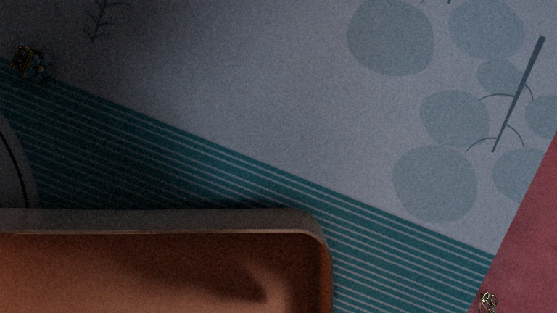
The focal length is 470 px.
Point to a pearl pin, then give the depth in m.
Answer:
(485, 298), 0.378 m

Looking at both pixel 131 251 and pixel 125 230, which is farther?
pixel 131 251

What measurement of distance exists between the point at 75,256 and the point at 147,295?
4.4 cm

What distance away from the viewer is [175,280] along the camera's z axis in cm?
25.3

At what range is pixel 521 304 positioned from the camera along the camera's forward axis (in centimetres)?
38.7

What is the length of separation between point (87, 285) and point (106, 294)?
0.037 feet

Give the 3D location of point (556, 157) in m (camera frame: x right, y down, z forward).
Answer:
(0.223, 0.001, 0.376)

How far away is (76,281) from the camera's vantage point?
25.3 cm

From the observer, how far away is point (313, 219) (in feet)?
0.783

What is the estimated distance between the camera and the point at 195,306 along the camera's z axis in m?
0.254

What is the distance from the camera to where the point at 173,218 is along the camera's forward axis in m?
0.228

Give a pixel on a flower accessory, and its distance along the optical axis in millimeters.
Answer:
(33, 61), 233 millimeters

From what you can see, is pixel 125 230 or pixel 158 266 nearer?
pixel 125 230

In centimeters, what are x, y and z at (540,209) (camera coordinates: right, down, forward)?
(21.3, 4.3, 38.0)

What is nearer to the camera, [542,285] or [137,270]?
[137,270]

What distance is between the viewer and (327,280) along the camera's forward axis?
215 mm

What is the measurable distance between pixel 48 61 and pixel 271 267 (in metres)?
0.159

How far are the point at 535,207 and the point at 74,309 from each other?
34.6cm

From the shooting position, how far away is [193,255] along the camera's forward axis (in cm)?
25.2
